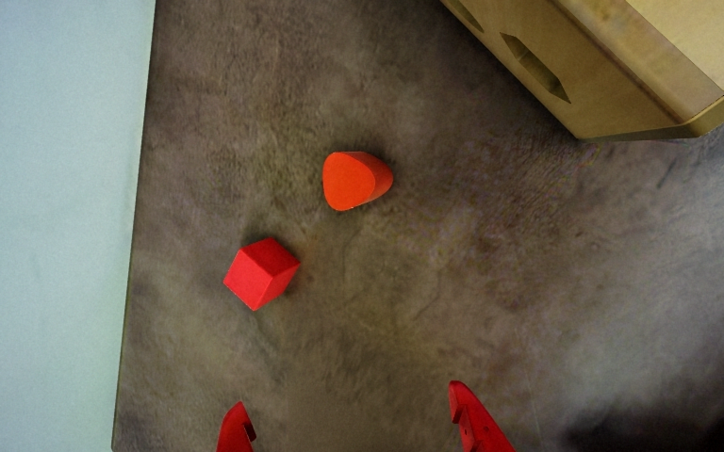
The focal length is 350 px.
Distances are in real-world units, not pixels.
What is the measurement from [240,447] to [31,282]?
366 mm

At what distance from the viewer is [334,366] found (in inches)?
11.78

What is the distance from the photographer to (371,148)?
24.5 centimetres

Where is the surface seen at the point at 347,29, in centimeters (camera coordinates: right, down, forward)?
(-1.0, -13.3, 23.5)

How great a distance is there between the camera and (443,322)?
0.822 ft

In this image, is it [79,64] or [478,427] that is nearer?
[478,427]

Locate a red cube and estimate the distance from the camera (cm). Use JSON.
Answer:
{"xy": [262, 282], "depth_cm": 26.0}

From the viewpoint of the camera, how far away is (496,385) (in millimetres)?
244

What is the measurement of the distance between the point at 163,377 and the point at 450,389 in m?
0.412

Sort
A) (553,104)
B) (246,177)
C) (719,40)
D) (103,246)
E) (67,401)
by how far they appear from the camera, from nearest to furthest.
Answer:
(719,40) < (553,104) < (246,177) < (103,246) < (67,401)

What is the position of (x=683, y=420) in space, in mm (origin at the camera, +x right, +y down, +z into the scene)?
(188, 114, 203)

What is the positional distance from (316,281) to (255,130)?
13.3 centimetres

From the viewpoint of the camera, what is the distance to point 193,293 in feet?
1.157

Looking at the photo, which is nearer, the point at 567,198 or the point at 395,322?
the point at 567,198

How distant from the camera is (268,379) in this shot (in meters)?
0.335

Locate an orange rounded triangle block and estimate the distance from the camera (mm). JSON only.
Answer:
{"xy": [350, 191], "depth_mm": 220}

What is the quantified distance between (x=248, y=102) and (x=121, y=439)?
1.629 feet

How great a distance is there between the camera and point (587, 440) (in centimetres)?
22.7

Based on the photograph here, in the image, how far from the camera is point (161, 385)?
0.409m
